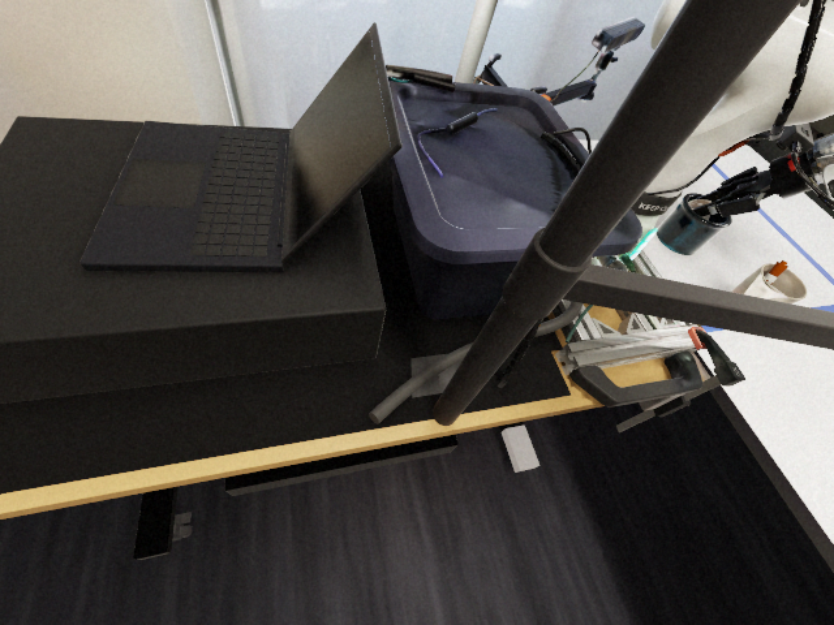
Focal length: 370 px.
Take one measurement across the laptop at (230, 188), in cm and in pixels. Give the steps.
Physical size ≈ 36.0 cm
Opposite edges: (83, 252), (395, 118)
Size in the image = √((395 - 83)² + (252 - 118)²) = 340 px
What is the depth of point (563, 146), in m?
0.567
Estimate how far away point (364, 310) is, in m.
0.435
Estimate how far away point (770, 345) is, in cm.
71.8
